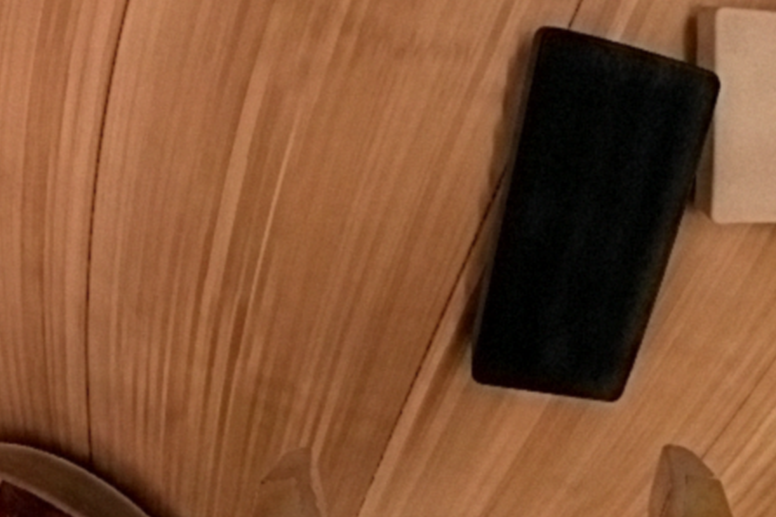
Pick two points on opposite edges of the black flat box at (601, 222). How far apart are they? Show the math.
True span ≈ 6.1 cm
Edge pixels: (499, 201), (674, 238)
Span in pixels = √((674 − 499)² + (238 − 201)²) = 179 px
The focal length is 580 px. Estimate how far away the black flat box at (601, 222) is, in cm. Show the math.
Depth = focal length × true span ÷ span in pixels = 580 × 6.1 ÷ 179 = 19.8 cm
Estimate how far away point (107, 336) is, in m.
0.240
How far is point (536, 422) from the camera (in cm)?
26.4
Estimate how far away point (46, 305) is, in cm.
23.1
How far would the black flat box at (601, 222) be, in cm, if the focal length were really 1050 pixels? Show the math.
Depth = focal length × true span ÷ span in pixels = 1050 × 6.1 ÷ 179 = 35.8 cm
